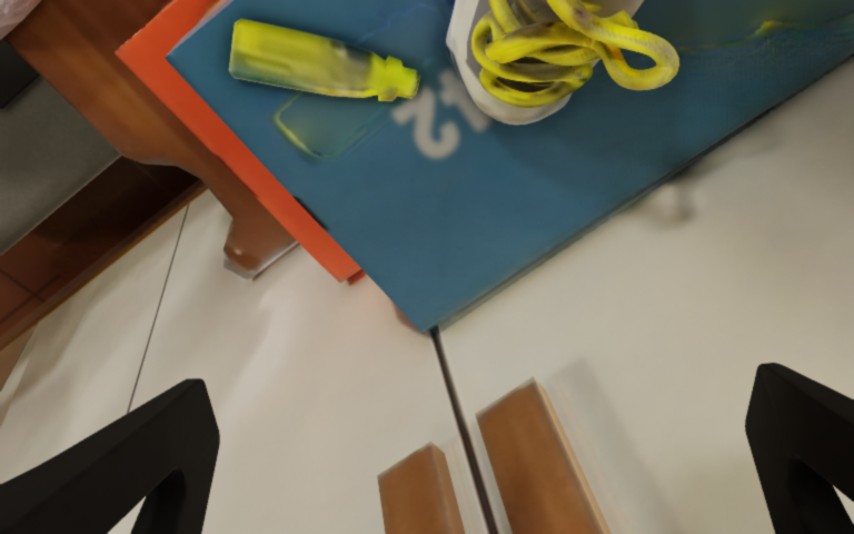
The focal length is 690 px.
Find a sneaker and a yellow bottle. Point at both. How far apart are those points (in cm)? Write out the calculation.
Sneaker: pixel (555, 51), depth ≈ 27.3 cm
Yellow bottle: pixel (306, 52), depth ≈ 32.5 cm
Offset across the image ≈ 10.8 cm
Depth offset = 32.5 - 27.3 = 5.2 cm
Total distance = √(offset across the image² + depth offset²) = √(10.8² + 5.2²) = 12.0 cm
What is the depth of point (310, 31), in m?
0.327
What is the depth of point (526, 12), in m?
0.272
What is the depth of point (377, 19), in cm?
32.9
